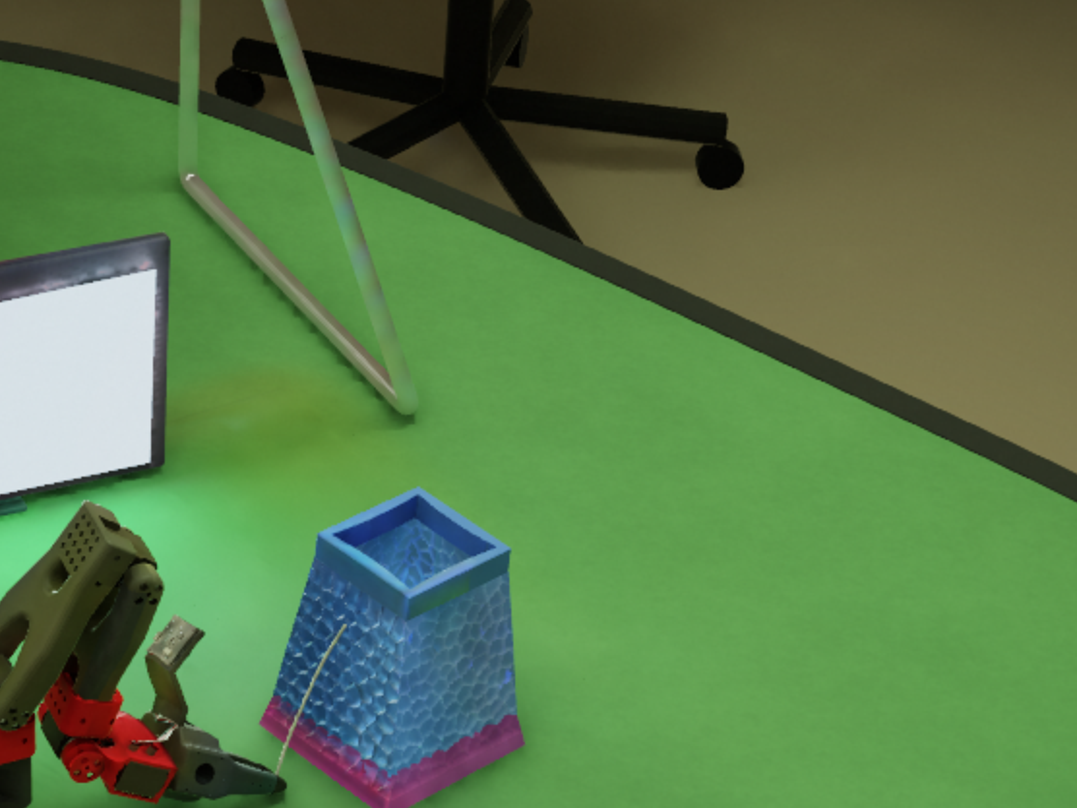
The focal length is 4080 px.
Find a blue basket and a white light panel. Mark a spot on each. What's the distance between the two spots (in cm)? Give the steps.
Blue basket: pixel (450, 605), depth ~ 265.5 cm
White light panel: pixel (55, 349), depth ~ 289.3 cm
Difference across the image ~ 33.3 cm
Depth difference = 289.3 - 265.5 = 23.8 cm
Total distance = sqrt(difference across the image**2 + depth difference**2) = sqrt(33.3**2 + 23.8**2) = 40.9 cm
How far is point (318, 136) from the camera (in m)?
2.934
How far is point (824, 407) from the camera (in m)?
3.122
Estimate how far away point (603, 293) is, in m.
3.238
